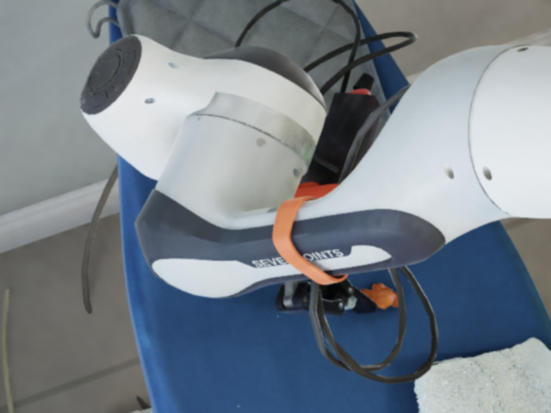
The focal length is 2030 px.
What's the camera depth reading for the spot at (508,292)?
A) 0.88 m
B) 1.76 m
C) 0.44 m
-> B) 1.76 m
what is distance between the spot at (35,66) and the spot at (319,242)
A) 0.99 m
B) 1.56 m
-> A) 0.99 m
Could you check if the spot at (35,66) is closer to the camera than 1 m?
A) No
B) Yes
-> A) No
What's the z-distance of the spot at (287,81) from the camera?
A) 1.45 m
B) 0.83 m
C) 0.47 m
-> A) 1.45 m
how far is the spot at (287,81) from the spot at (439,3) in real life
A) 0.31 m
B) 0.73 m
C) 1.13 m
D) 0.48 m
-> C) 1.13 m
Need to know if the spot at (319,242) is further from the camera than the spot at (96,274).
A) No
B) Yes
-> A) No
